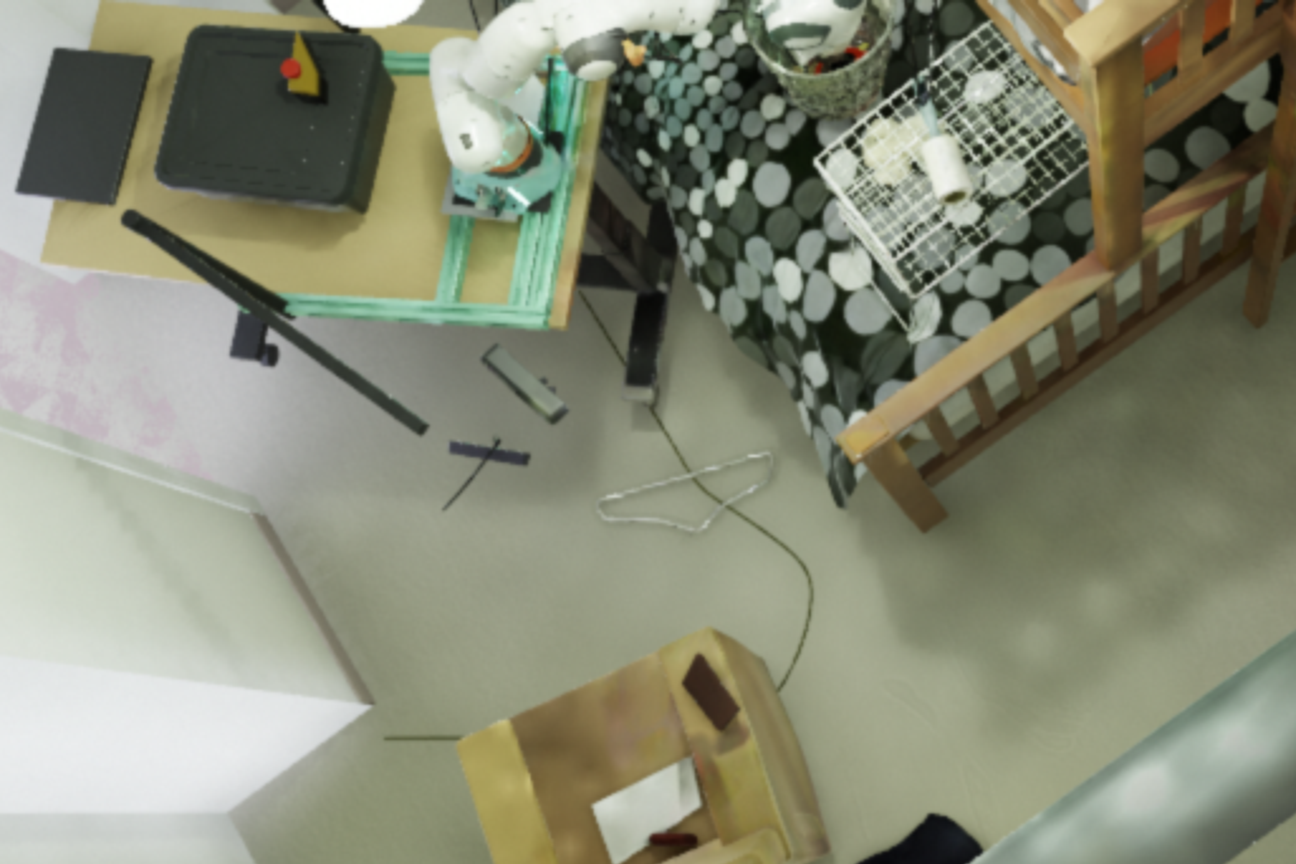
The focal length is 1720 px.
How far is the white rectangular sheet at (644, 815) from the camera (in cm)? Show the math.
True size ≈ 21.8 cm
Edge pixels: (603, 836), (697, 788)
Apparent size = sqrt((697 - 603)^2 + (836 - 788)^2) = 106 px
Distance = focal length * true size / apparent size = 1720 * 21.8 / 106 = 353.7 cm
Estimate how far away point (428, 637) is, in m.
4.181
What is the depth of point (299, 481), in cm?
433.9
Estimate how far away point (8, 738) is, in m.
3.117
